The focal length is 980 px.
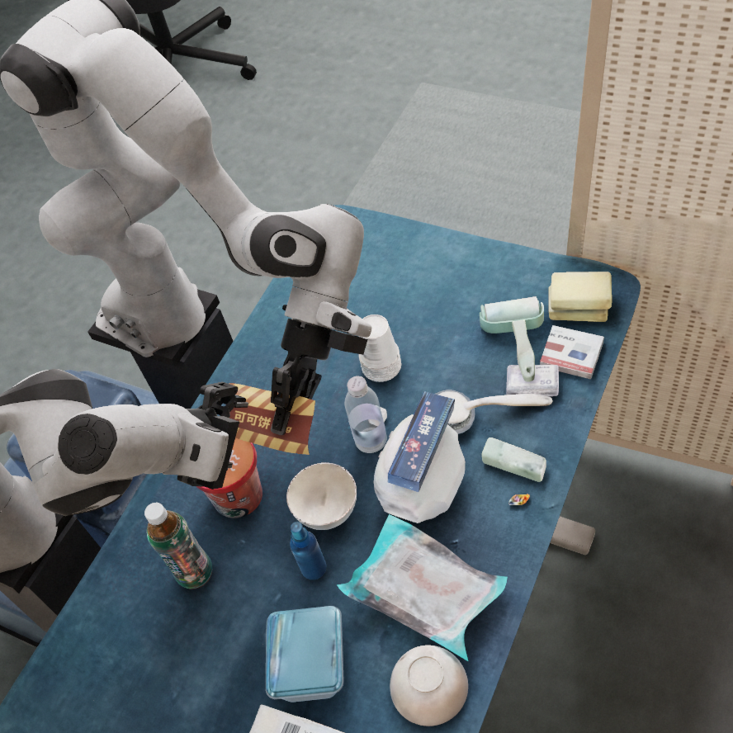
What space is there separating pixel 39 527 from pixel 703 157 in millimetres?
1281

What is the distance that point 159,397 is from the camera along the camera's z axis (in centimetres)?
208.3

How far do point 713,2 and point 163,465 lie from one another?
1.014m

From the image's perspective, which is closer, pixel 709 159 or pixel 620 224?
pixel 709 159

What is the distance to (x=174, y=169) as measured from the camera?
139.7 cm

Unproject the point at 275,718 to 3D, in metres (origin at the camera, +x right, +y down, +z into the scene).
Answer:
(-0.129, 0.500, 1.385)

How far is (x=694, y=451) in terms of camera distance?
237.7cm

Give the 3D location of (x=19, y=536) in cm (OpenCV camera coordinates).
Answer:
(-57.0, 27.9, 161.1)

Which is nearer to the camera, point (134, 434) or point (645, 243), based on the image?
point (134, 434)

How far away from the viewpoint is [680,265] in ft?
6.141

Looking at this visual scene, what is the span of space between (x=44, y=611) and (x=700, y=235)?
4.524 feet

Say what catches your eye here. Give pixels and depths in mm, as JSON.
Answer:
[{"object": "round bowl", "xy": [309, 492], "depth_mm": 1660}, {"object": "white utensil", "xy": [461, 412], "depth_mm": 1692}, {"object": "yellow sponge", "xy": [565, 295], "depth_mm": 1771}]

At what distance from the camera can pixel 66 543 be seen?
1.708 meters

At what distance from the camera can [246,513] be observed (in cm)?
166.2

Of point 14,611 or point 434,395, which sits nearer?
point 434,395

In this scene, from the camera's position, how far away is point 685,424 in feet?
7.548

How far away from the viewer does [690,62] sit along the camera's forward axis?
1.500 m

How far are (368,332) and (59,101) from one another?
0.540 meters
